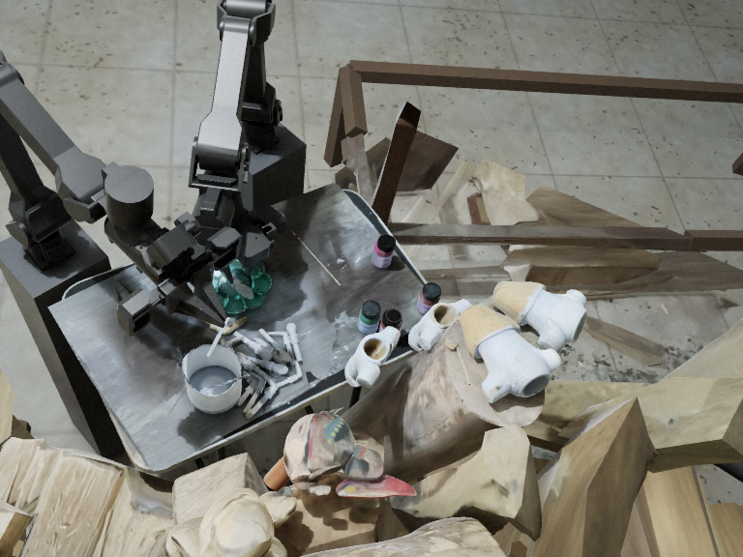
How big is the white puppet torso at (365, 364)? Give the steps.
True span ≈ 11.5 cm
Opposite edges: (352, 386), (390, 326)
Span in the image = √((390 - 352)² + (386 - 326)²) = 71 px
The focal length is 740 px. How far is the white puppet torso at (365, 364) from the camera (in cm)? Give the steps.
Depth = focal length × true span / span in the image = 740 × 11.5 / 71 = 119.9 cm
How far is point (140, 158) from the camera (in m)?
2.299
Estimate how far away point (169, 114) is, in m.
2.413
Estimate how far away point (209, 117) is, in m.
1.060
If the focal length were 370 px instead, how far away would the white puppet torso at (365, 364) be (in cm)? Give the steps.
Depth = focal length × true span / span in the image = 370 × 11.5 / 71 = 59.9 cm
